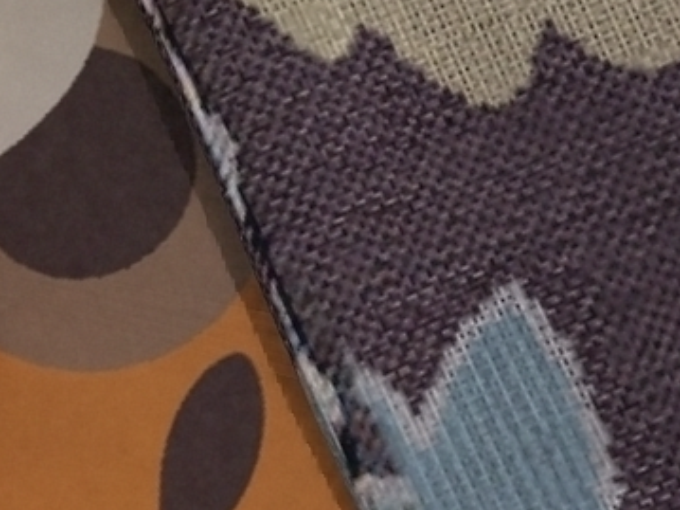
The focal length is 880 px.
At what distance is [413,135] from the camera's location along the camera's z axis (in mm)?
210

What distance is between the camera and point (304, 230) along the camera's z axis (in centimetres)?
20.0

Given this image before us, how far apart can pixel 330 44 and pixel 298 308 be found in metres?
0.062

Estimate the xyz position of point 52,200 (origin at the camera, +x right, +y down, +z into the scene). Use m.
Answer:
(-0.071, -0.014, 0.213)

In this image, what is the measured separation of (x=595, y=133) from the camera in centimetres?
21.5

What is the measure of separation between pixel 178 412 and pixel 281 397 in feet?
0.083

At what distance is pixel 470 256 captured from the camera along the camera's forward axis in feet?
0.691

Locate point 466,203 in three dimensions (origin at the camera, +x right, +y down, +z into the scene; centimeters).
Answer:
(2.9, -1.2, 21.1)

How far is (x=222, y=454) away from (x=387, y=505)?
1.62 inches

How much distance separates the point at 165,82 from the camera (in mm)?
217

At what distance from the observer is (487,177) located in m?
0.213

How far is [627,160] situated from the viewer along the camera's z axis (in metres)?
0.214

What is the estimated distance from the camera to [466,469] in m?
0.207

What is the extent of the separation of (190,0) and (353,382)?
0.311 ft

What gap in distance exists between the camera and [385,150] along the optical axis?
0.207 meters

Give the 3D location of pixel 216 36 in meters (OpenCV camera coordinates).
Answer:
(-0.028, -0.050, 0.201)
